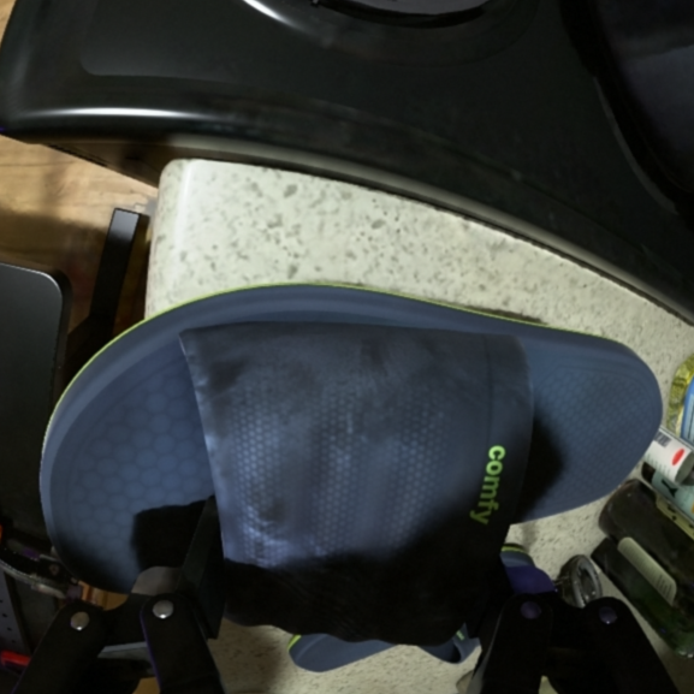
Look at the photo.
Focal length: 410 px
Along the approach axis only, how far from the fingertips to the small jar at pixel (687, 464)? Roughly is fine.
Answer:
Approx. 15 cm
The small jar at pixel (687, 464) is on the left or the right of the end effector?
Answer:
Right
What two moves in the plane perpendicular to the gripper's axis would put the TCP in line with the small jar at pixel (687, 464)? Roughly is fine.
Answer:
Right by 35 cm, then down by 11 cm
